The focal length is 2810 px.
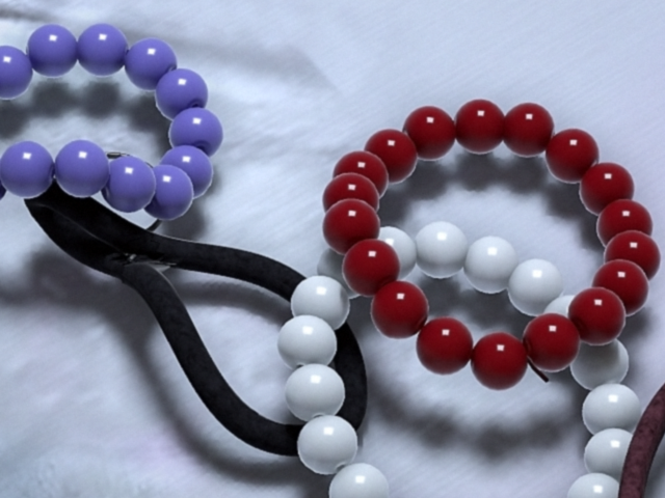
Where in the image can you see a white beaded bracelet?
(312,302)

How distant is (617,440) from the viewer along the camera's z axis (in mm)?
476

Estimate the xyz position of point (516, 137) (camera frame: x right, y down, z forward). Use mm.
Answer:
(34, -20, 514)

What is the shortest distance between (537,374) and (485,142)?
57 mm

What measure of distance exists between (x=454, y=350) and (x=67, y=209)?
2.92 inches

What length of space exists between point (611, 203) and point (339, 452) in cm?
7.2

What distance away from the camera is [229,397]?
48.0cm

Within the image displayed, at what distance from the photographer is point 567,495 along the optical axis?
0.476 m

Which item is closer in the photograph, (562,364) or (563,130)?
(562,364)

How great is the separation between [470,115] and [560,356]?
0.193 feet

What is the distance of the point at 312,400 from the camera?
47.5 cm

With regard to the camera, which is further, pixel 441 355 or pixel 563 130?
pixel 563 130

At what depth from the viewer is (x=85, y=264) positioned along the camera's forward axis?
0.504 meters

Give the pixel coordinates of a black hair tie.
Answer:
(99, 238)

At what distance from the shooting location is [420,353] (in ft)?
1.574

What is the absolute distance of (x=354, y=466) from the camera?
0.473m

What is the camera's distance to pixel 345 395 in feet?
1.598

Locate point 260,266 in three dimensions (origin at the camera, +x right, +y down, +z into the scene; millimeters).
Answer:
(-13, 3, 502)

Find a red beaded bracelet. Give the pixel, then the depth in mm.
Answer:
(617, 275), 485 mm

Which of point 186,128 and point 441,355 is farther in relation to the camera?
point 186,128
